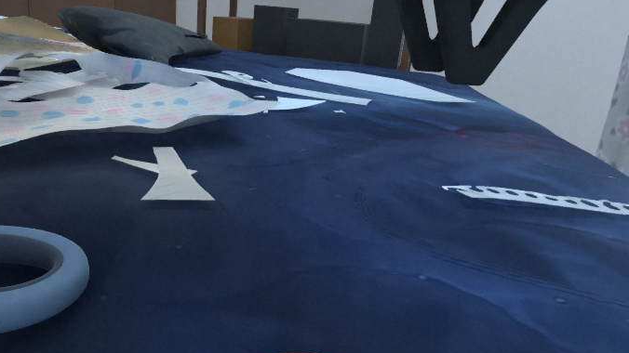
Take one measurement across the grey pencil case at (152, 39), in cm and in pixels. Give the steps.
Actual size ≈ 22.3 cm
Edge pixels: (61, 21), (218, 53)
Size in the image = √((218 - 61)² + (53 - 21)²) = 160 px
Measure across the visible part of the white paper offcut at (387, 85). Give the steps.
Actual size ≈ 21.1 cm
Edge pixels: (290, 69), (463, 98)
Size in the image = √((463 - 290)² + (98 - 69)²) = 175 px
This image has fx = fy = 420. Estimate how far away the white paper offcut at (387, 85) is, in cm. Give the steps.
Distance = focal length × actual size / size in the image = 420 × 21.1 / 175 = 50.6 cm
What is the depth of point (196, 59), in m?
0.596
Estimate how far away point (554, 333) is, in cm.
11.9
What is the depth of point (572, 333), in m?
0.119
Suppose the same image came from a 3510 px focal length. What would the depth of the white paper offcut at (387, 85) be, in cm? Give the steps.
Distance = focal length × actual size / size in the image = 3510 × 21.1 / 175 = 423.2 cm
